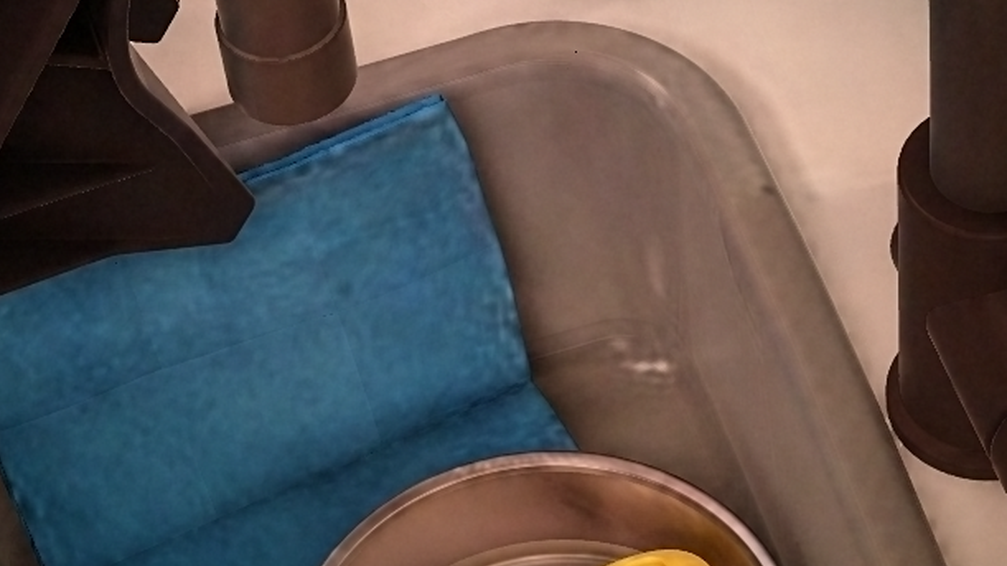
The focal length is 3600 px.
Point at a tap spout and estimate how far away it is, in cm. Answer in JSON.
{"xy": [287, 81], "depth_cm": 62.1}
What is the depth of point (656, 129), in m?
0.72
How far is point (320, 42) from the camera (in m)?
0.62
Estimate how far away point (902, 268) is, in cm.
62.9
